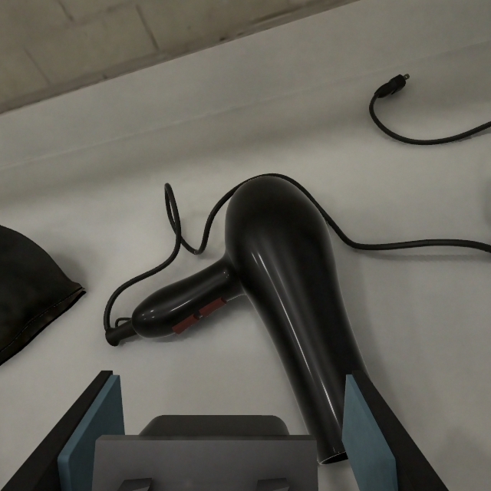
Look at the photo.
To bring the jaws onto the black hair dryer at [276, 245] vertically in the wrist view, the gripper should travel 3.6 cm up.
To bring the jaws onto the black hair dryer power cord at [211, 218] vertically in the wrist view, the gripper should travel 4.3 cm up.
To bring the jaws onto point [372, 248] vertically in the wrist view, the gripper should travel 2.3 cm up.
